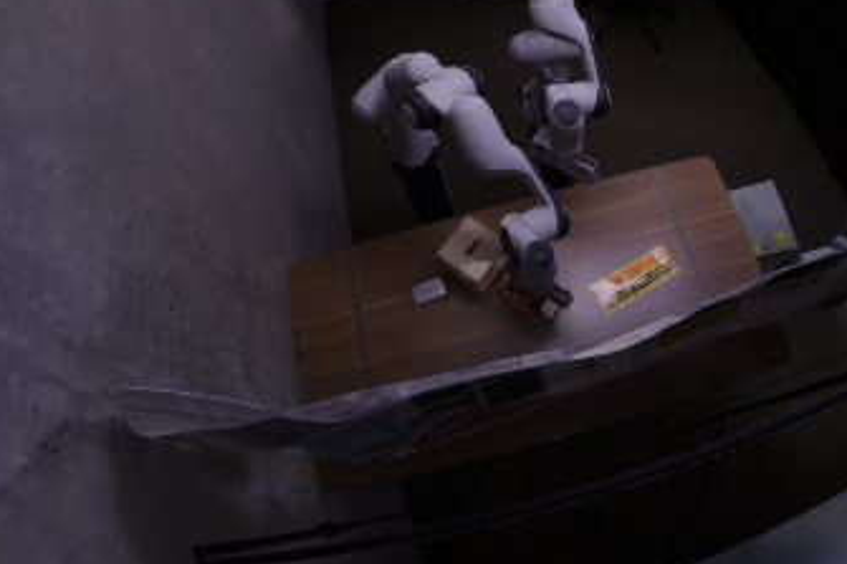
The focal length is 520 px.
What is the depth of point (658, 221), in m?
1.59
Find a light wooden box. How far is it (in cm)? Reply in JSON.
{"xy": [484, 249], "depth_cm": 148.8}
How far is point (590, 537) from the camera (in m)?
2.08
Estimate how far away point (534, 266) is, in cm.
120.0
